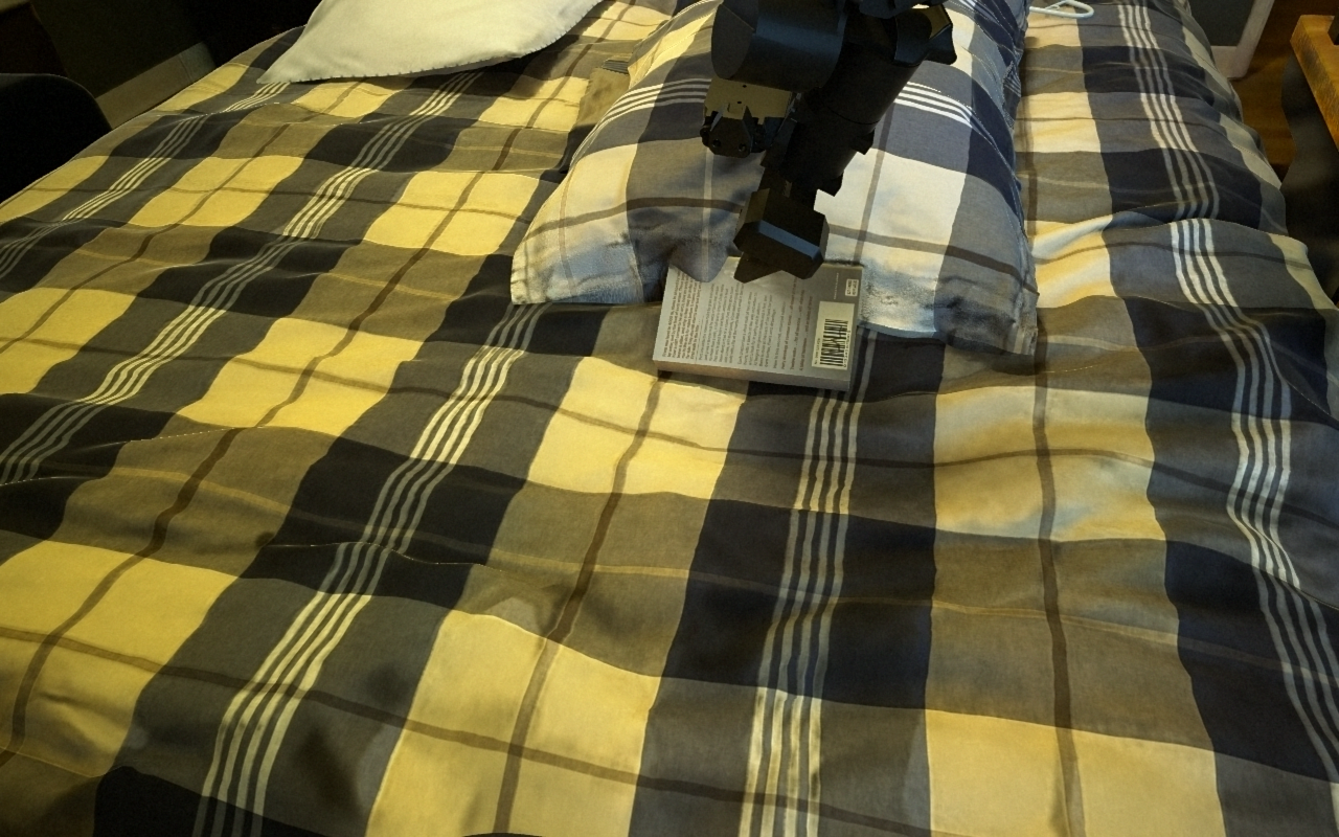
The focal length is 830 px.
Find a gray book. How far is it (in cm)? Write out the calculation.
Pixel: (797, 337)
Edges: (661, 308), (855, 329)
Span in the image = √((855 − 661)² + (329 − 308)²) = 195 px
True span ≈ 17.1 cm
Depth = focal length × true span ÷ span in the image = 830 × 17.1 ÷ 195 = 72.8 cm
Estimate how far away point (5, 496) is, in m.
0.589
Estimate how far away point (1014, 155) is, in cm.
81.5
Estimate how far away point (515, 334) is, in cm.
75.8
